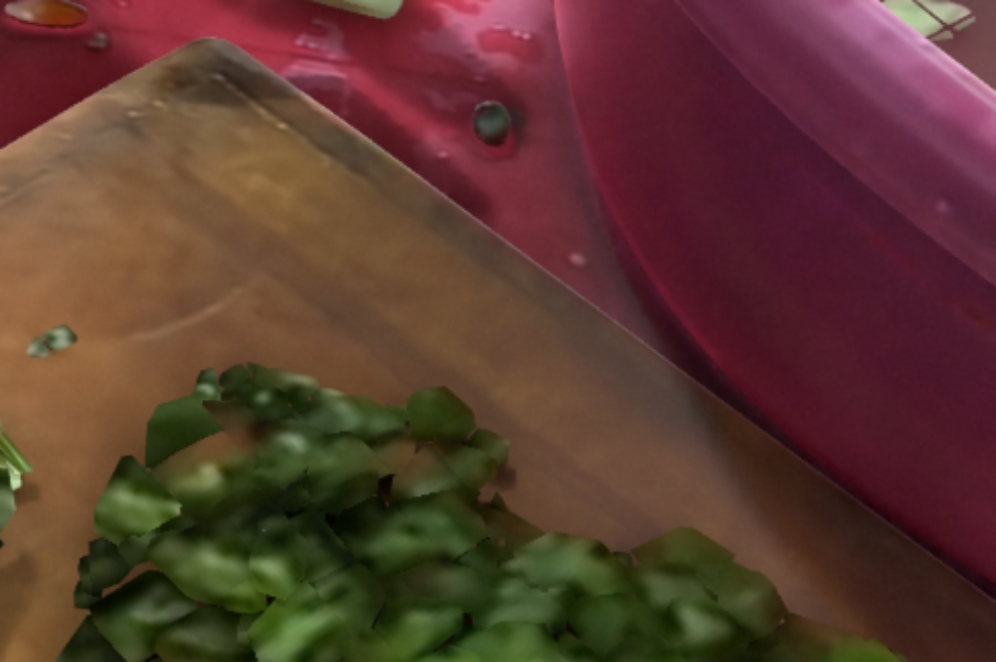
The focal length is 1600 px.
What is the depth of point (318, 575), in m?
0.220
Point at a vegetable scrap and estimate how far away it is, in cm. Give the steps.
Pixel: (70, 11)
Edge pixels: (6, 11), (87, 11)
Span in pixels = 87 - 6 = 81 px
Physical span: about 1.7 cm
Distance = focal length * physical span / span in pixels = 1600 * 1.7 / 81 = 33.6 cm
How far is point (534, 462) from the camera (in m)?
0.264
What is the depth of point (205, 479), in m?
0.229
